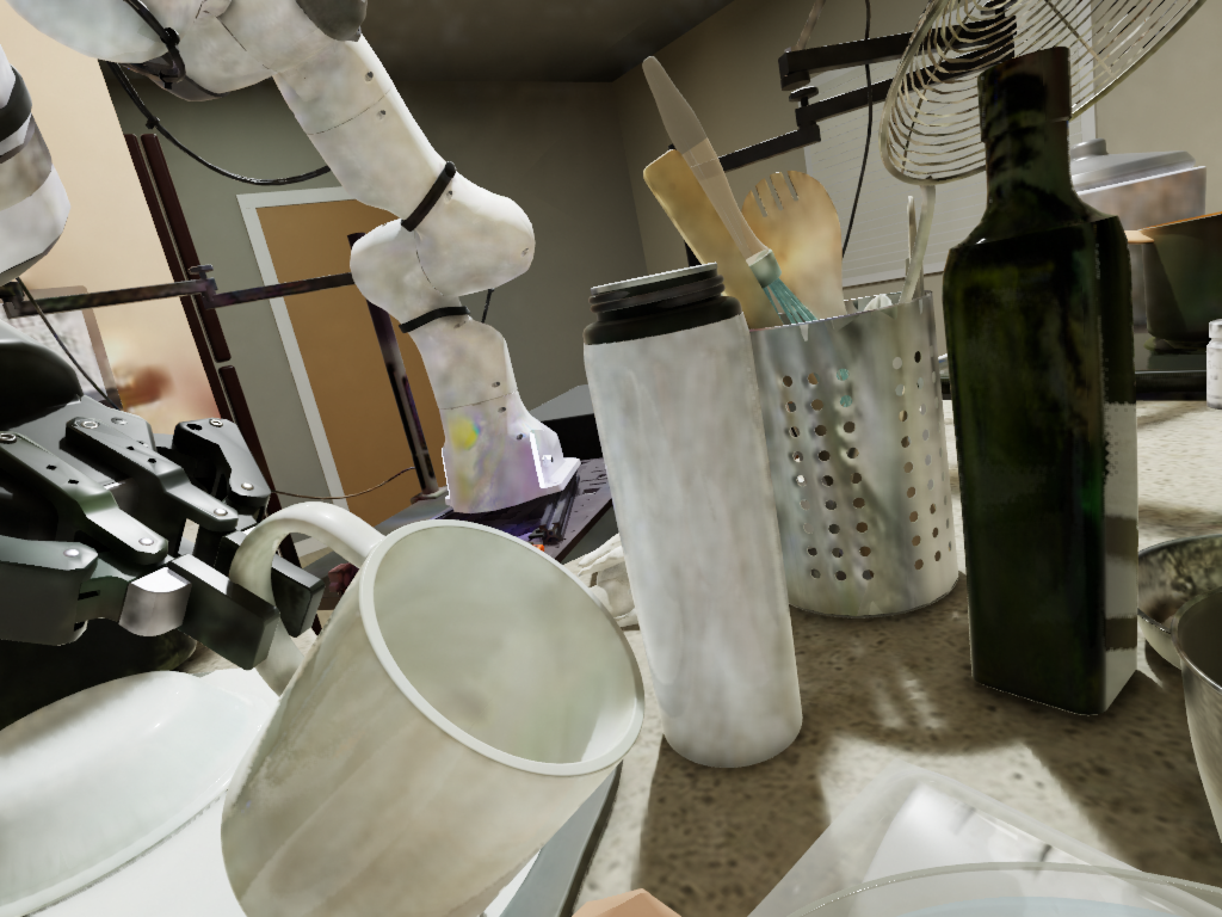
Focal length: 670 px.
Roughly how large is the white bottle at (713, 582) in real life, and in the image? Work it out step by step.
True size ≈ 21.8 cm
Endpoints: (652, 274), (750, 765)
Apparent size = √((750 − 652)² + (765 − 274)²) = 501 px
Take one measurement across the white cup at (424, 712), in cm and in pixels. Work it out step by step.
True size ≈ 10.4 cm
Endpoints: (273, 708), (643, 719)
Apparent size = √((643 − 273)² + (719 − 708)²) = 370 px
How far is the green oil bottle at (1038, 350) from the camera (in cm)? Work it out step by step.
True size ≈ 26.6 cm
Endpoints: (1028, 53), (1052, 706)
Apparent size = √((1052 − 1028)² + (706 − 53)²) = 653 px
Depth = focal length × true size ÷ apparent size = 670 × 26.6 ÷ 653 = 27.3 cm
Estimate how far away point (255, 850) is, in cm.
18.3
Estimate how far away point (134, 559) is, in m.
0.199
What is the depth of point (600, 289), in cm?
26.8
